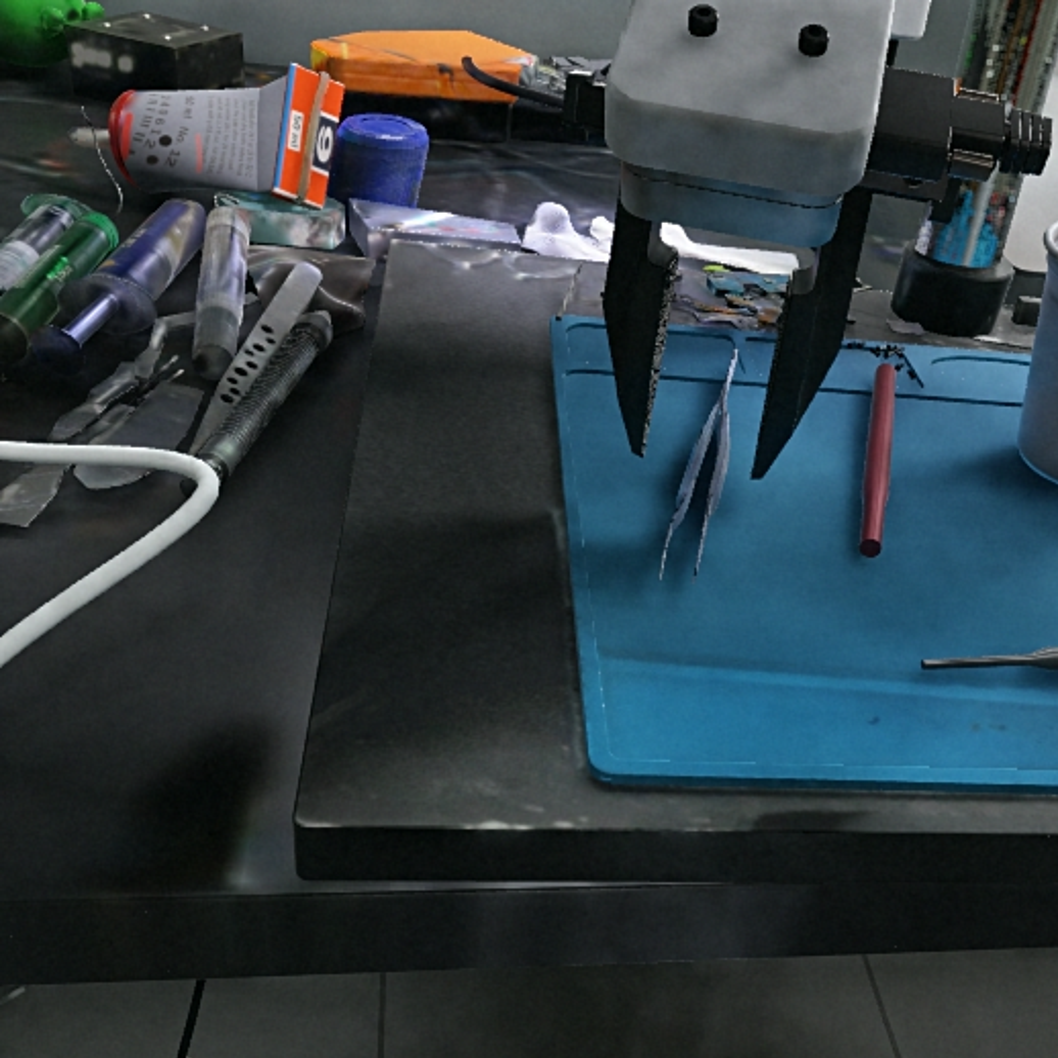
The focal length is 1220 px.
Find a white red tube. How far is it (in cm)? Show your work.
Position in the image: (282, 123)
Endpoints: (110, 117), (334, 140)
Apparent span = √((334 - 110)² + (140 - 117)²) = 225 px
Actual span ≈ 8.8 cm
Distance from the camera = focal length · actual span / apparent span = 1220 · 8.8 / 225 = 47.7 cm
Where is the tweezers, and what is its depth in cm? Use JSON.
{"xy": [724, 450], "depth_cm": 35.3}
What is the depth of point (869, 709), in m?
0.282
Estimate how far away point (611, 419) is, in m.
0.377
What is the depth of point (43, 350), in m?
0.380
